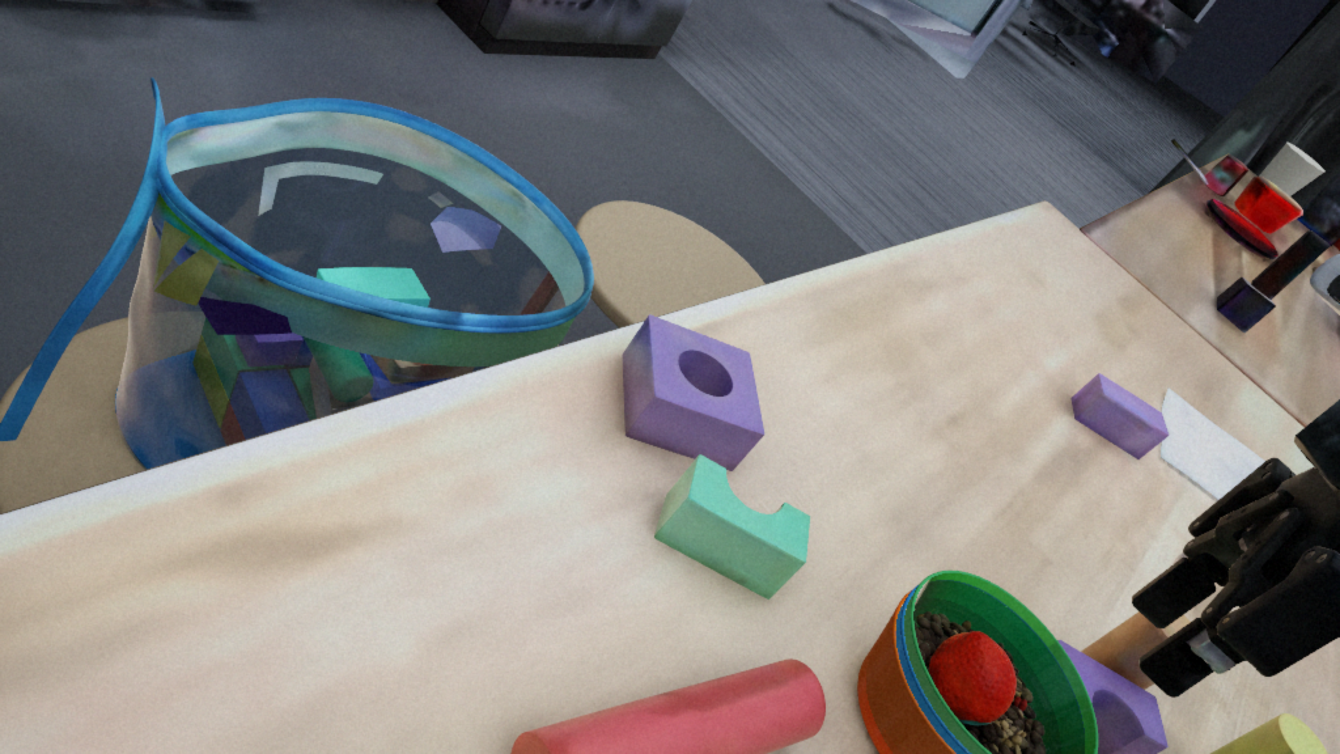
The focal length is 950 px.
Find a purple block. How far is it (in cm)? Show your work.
Pixel: (681, 407)
Endpoints: (623, 369), (762, 422)
Span in the image = sqrt((762 - 623)^2 + (422 - 369)^2) = 149 px
True span ≈ 9.4 cm
Distance = focal length * true span / span in the image = 950 * 9.4 / 149 = 59.9 cm
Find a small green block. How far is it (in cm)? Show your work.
Pixel: (708, 524)
Endpoints: (668, 491), (801, 565)
Span in the image = sqrt((801 - 668)^2 + (565 - 491)^2) = 152 px
True span ≈ 8.4 cm
Distance = focal length * true span / span in the image = 950 * 8.4 / 152 = 52.5 cm
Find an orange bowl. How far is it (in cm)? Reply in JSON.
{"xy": [895, 724], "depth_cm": 48.0}
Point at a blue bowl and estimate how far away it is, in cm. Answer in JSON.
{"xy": [899, 631], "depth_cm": 48.8}
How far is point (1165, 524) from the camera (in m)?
0.848
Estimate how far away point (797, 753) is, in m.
0.473
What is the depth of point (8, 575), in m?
0.350
